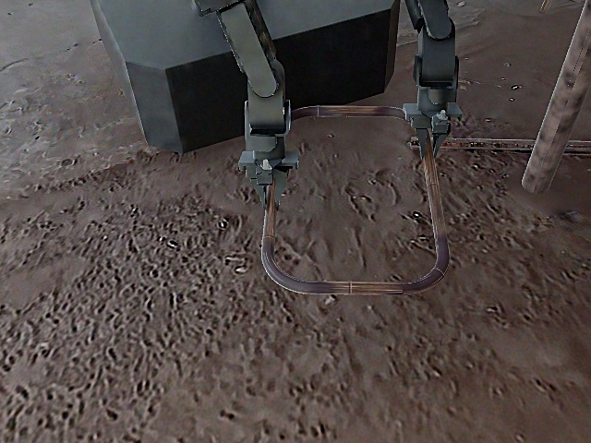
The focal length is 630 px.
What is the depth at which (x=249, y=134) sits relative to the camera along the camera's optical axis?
1.059 meters

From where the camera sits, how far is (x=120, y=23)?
4.256ft

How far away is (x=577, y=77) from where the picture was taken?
42.08 inches

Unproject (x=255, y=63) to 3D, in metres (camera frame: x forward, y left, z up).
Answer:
(0.993, 0.063, 0.250)

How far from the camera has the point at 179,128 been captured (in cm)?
128.3

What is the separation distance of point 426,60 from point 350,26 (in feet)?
0.775

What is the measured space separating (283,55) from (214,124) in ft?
0.657

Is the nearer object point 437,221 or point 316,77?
point 437,221

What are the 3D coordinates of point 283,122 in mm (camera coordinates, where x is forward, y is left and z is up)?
(1053, 19, 166)

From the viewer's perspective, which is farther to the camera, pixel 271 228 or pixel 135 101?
pixel 135 101

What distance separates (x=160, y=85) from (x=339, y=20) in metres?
0.383

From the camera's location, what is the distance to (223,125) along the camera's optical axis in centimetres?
132.5

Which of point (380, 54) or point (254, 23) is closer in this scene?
point (254, 23)

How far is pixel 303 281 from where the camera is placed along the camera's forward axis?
1.017 meters

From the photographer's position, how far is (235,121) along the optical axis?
4.360 ft

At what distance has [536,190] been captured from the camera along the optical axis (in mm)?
1272

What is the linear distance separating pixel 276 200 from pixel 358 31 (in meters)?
0.434
